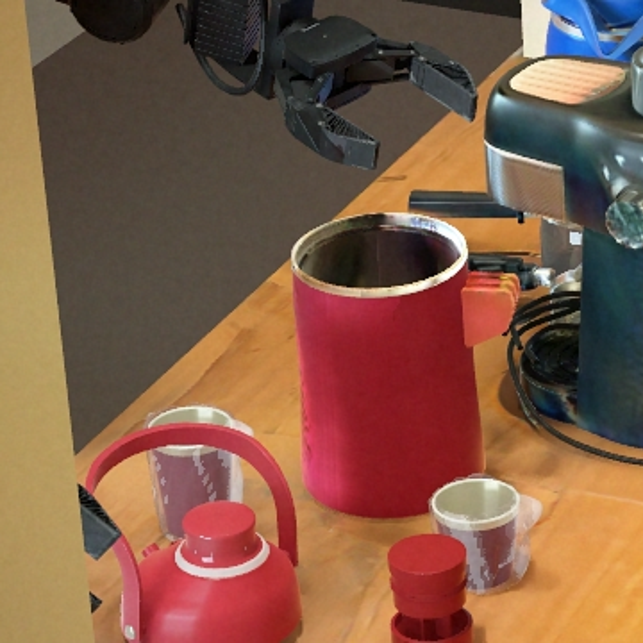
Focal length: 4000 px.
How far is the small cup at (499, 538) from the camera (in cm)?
300.0
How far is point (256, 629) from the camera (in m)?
2.83
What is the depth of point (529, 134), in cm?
304.3
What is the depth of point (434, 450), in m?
3.00
